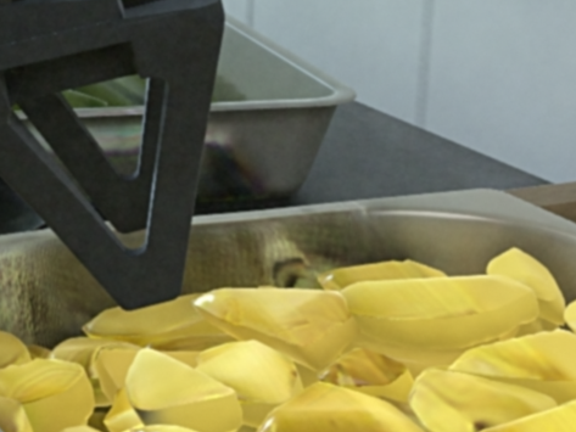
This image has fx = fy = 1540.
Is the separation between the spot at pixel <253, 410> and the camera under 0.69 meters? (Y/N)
Y
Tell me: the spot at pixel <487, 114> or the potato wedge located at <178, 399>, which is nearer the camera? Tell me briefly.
The potato wedge located at <178, 399>, it seems.
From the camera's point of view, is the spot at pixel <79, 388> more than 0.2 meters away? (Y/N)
Y
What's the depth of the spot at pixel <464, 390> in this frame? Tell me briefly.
Roughly 0.445 meters.
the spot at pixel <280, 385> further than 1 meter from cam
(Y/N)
N
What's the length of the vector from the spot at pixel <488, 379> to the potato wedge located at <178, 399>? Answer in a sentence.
It comes to 0.103 meters.
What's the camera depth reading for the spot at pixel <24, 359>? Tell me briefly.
0.474 meters or so.
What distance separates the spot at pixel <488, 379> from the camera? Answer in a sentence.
It's about 0.464 meters away.
